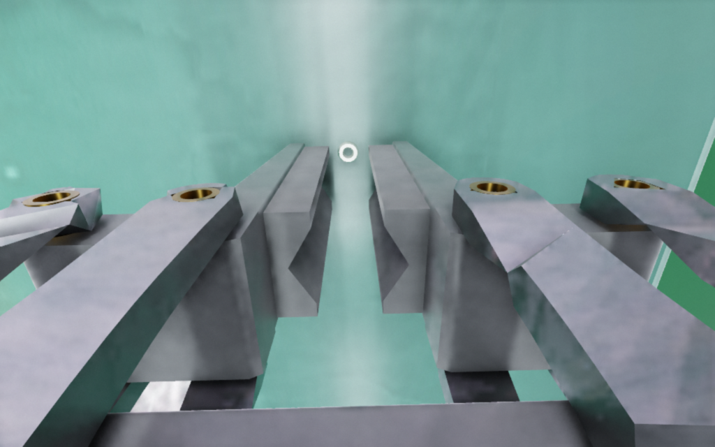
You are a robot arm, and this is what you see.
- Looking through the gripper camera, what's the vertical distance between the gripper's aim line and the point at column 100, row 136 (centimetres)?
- In the wrist camera image, the vertical offset of the point at column 100, row 136 from the gripper's pointing line is 1.3 cm up.
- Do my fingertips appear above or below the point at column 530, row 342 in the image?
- The fingertips appear above the point at column 530, row 342 in the image.
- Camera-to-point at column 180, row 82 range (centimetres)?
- From where the picture was taken, the point at column 180, row 82 is about 10.2 cm away.
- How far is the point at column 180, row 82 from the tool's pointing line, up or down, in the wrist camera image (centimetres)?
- The TCP, moving up or down in the tool frame to center on the point at column 180, row 82, needs to go 2.8 cm up.
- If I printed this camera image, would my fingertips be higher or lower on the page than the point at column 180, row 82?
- In the camera image, the fingertips appear lower than the point at column 180, row 82.
